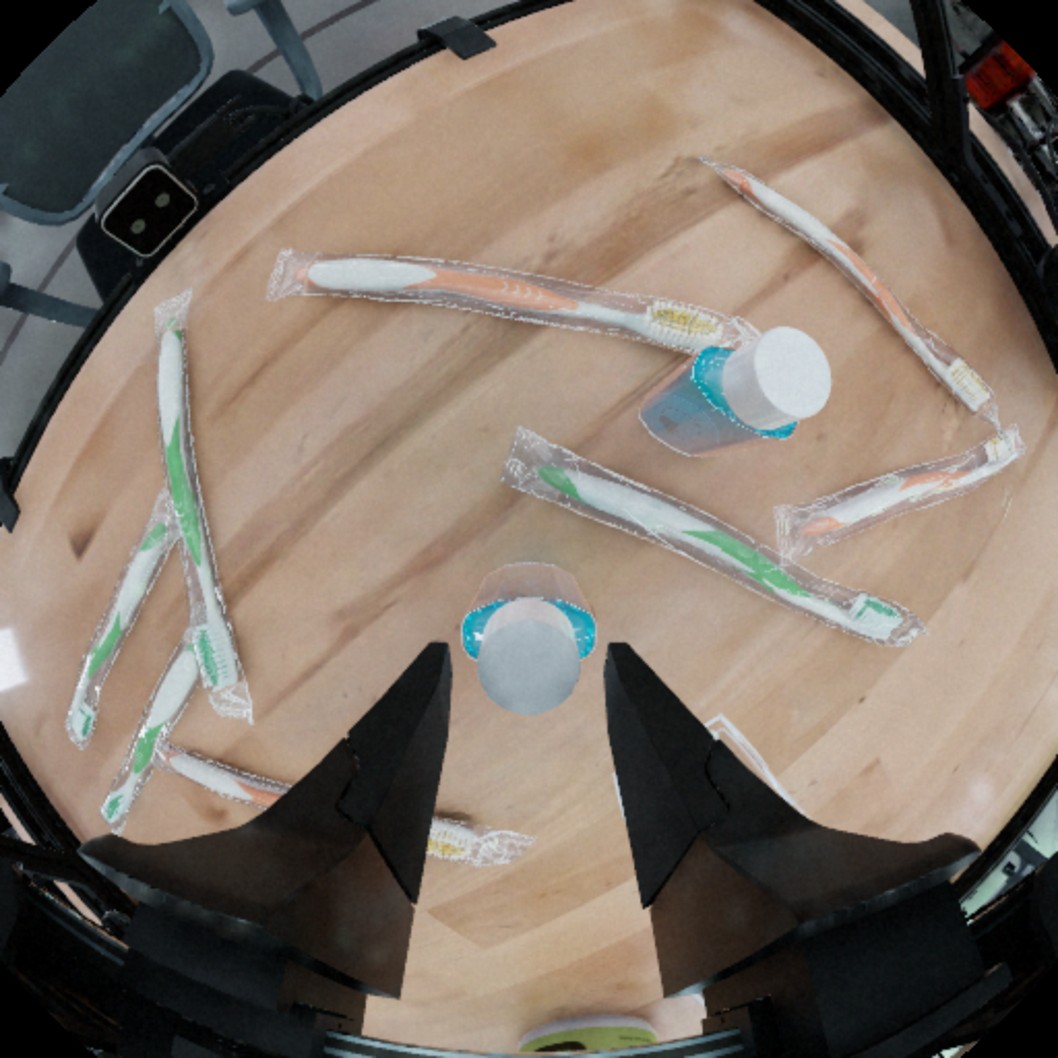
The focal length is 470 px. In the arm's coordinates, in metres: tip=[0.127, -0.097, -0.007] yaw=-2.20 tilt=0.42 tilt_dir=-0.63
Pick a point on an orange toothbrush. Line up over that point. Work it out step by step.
Orange toothbrush: at (257, 790)
Where the gripper would land: (531, 648)
Gap right in the picture ≈ -0.135 m
Gap up in the picture ≈ -0.104 m
Picture right, in the arm's axes = (cos(yaw), sin(yaw)) = (cos(-2.20), sin(-2.20)) = (-0.589, -0.808)
Picture up, in the arm's axes = (-sin(yaw), cos(yaw)) = (0.808, -0.589)
Move = gap right · picture right + gap up · picture up = -0.135 · (-0.589, -0.808) + (-0.104) · (0.808, -0.589) = (-0.005, 0.170) m
Target = tip + move = (0.127, -0.097) + (-0.005, 0.170) = (0.122, 0.073) m
Length of the move = √((-0.005)² + 0.170²) = 0.170 m
Lined up before the move (within 0.02 m)? 0.170 ≥ 0.02, so no
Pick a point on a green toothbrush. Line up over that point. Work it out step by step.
Green toothbrush: at (141, 765)
Where the gripper would land: (531, 648)
Gap right in the picture ≈ -0.224 m
Gap up in the picture ≈ -0.111 m
Picture right, in the arm's axes = (cos(yaw), sin(yaw)) = (cos(-2.20), sin(-2.20)) = (-0.589, -0.808)
Picture up, in the arm's axes = (-sin(yaw), cos(yaw)) = (0.808, -0.589)
Move = gap right · picture right + gap up · picture up = -0.224 · (-0.589, -0.808) + (-0.111) · (0.808, -0.589) = (0.042, 0.246) m
Target = tip + move = (0.127, -0.097) + (0.042, 0.246) = (0.169, 0.149) m
Length of the move = √(0.042² + 0.246²) = 0.250 m
Lined up before the move (within 0.02 m)? 0.250 ≥ 0.02, so no
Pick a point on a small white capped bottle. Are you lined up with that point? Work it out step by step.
Small white capped bottle: at (707, 430)
Where the gripper would land: (531, 648)
Gap right in the picture ≈ 0.055 m
Gap up in the picture ≈ 0.057 m
Picture right, in the arm's axes = (cos(yaw), sin(yaw)) = (cos(-2.20), sin(-2.20)) = (-0.589, -0.808)
Picture up, in the arm's axes = (-sin(yaw), cos(yaw)) = (0.808, -0.589)
Move = gap right · picture right + gap up · picture up = 0.055 · (-0.589, -0.808) + 0.057 · (0.808, -0.589) = (0.014, -0.078) m
Target = tip + move = (0.127, -0.097) + (0.014, -0.078) = (0.141, -0.175) m
Length of the move = √(0.014² + (-0.078)²) = 0.079 m
Lined up (within 0.02 m)? 0.079 ≥ 0.02, so no
